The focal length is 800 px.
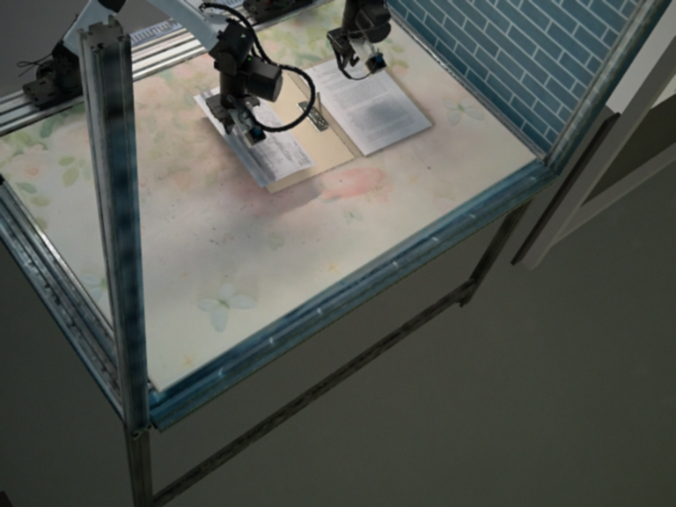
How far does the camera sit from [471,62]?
212.5 centimetres

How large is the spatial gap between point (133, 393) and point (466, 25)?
128.8 centimetres

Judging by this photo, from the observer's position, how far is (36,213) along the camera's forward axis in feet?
5.486

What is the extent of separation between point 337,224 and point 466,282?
0.834 m

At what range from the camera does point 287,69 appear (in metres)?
1.639

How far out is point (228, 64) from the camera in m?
1.591

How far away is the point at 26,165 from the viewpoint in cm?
173.3

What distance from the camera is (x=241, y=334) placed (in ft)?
5.263

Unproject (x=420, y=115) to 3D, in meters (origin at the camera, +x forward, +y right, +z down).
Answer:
(2.004, 0.205, -0.343)

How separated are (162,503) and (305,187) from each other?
2.836ft

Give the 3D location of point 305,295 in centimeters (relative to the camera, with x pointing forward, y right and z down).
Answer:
(167.8, -6.7, 8.7)

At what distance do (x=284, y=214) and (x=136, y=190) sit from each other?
34.39 inches

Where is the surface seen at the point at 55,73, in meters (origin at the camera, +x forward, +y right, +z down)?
(1.801, -0.632, -0.403)

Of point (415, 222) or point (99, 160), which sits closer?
point (99, 160)

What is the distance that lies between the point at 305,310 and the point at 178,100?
24.34 inches

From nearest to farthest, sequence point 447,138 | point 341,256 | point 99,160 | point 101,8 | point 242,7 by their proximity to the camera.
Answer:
point 99,160, point 101,8, point 341,256, point 447,138, point 242,7

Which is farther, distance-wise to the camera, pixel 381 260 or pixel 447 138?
pixel 447 138

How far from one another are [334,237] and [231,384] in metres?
0.411

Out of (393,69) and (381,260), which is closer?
(381,260)

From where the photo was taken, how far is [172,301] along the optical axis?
1.617 meters

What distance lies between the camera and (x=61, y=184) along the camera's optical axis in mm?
1722

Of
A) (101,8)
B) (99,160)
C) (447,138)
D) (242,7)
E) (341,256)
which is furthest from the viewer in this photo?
(242,7)

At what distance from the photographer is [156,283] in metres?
1.632
